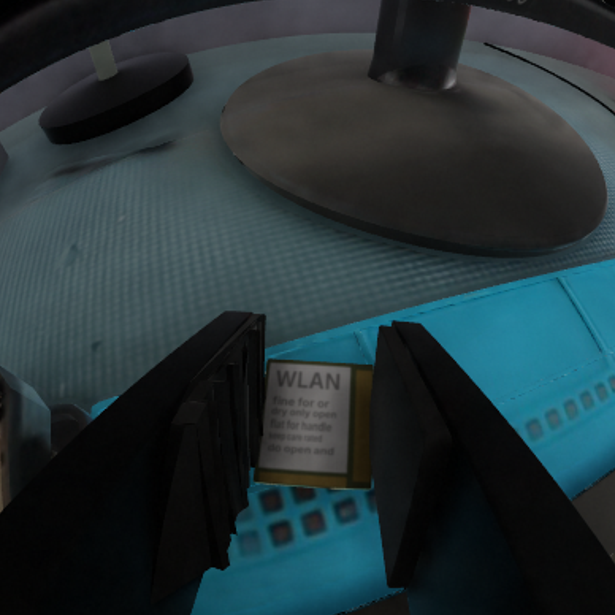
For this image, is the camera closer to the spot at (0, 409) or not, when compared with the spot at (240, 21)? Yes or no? yes
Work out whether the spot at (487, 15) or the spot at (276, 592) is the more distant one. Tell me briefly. The spot at (487, 15), I'd say.
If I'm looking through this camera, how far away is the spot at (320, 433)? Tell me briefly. Around 3.1 inches.
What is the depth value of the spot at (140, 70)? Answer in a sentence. That's 8.6 inches.
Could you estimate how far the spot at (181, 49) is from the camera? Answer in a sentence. I'd say 11.0 inches.
